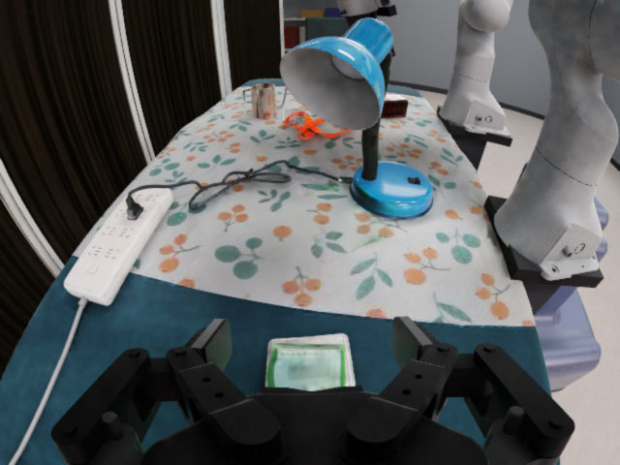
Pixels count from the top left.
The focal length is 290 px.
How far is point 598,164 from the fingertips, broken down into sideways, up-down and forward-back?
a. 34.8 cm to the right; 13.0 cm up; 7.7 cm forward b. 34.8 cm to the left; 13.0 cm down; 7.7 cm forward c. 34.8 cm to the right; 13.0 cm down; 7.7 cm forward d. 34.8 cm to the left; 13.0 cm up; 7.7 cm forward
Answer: a.
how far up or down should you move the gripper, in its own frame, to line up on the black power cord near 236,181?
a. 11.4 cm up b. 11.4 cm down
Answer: a.
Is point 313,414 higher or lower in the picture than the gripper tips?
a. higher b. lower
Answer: b.
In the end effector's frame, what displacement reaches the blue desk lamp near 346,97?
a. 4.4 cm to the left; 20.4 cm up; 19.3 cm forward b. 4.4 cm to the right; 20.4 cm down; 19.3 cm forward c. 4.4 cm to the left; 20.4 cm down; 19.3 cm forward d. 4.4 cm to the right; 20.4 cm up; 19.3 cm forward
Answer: d.
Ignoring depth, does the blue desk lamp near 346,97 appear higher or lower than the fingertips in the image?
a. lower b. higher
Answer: b.
